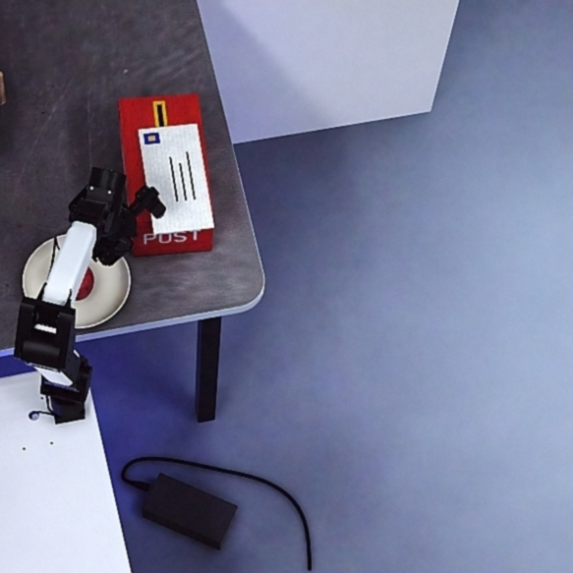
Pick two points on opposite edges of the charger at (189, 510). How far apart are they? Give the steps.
Real span ~ 19.4 cm
Opposite edges: (149, 493), (229, 528)
Span in pixels = sqrt((229 - 149)**2 + (528 - 493)**2) = 87 px
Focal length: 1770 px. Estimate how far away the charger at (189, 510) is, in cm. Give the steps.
Depth = focal length * real span / span in pixels = 1770 * 19.4 / 87 = 394.7 cm
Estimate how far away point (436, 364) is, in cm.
415.4
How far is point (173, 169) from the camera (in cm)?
326.3
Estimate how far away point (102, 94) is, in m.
3.477
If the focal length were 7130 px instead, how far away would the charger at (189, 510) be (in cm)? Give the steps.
Depth = focal length * real span / span in pixels = 7130 * 19.4 / 87 = 1589.9 cm
